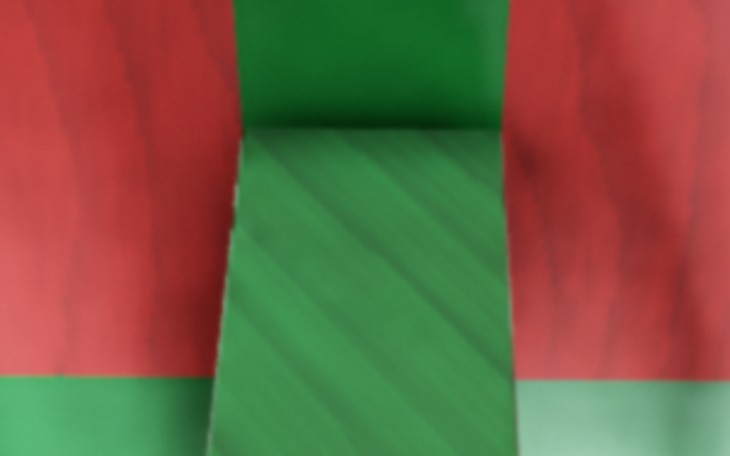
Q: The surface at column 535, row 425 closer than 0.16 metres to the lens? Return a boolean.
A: True
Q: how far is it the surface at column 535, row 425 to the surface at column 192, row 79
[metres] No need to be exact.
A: 0.03 metres.
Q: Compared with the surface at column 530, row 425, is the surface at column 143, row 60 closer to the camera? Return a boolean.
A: True
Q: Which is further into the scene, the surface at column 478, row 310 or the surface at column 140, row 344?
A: The surface at column 140, row 344.
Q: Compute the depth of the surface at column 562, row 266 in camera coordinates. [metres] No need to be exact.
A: 0.10 metres.
